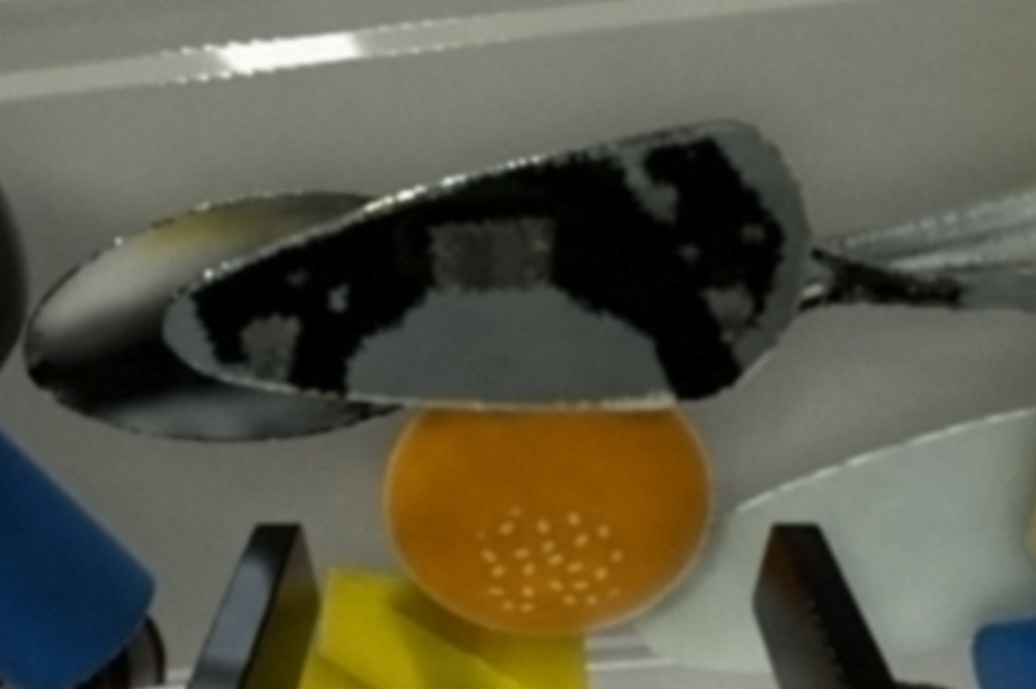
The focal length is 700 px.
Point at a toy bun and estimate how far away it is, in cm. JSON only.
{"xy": [483, 483], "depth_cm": 11.7}
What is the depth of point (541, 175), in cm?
8.9
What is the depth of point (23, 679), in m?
0.125
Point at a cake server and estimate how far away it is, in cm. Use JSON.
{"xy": [500, 314], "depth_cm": 10.2}
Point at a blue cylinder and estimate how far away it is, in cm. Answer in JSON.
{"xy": [55, 616], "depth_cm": 12.3}
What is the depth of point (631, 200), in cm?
9.2
